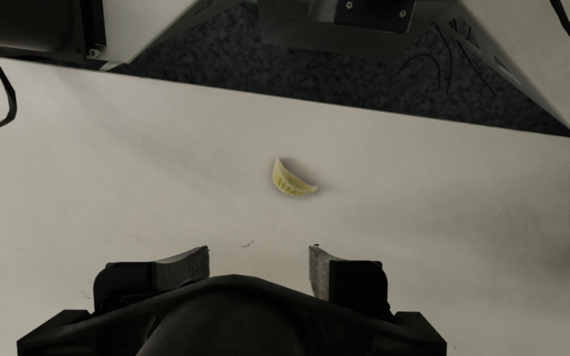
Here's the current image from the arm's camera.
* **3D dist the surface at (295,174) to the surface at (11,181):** 333 millimeters.
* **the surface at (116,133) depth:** 271 millimeters.
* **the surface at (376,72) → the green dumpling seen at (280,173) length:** 848 millimeters.
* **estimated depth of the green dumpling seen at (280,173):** 254 millimeters.
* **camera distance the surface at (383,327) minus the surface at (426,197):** -201 millimeters.
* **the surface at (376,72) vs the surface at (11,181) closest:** The surface at (11,181).
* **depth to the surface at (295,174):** 280 millimeters.
